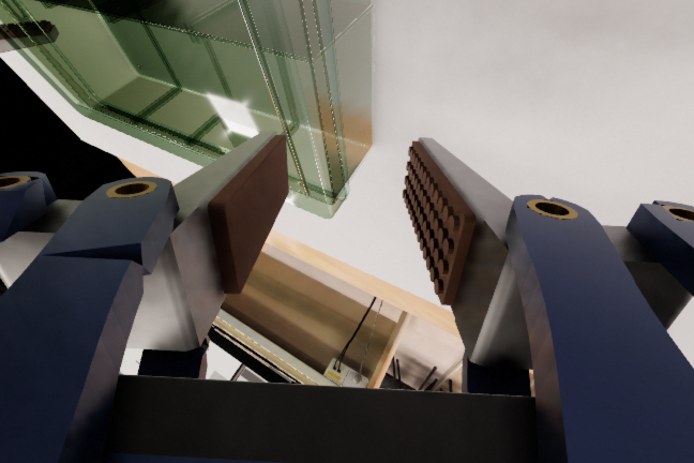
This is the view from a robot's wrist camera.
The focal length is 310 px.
gap fingertips pixel 590,167:
8.8 cm
fingertip-to-pixel 564,124 distance:
7.5 cm
offset from gripper axis to pixel 432,19:
right by 2.7 cm / up by 4.3 cm
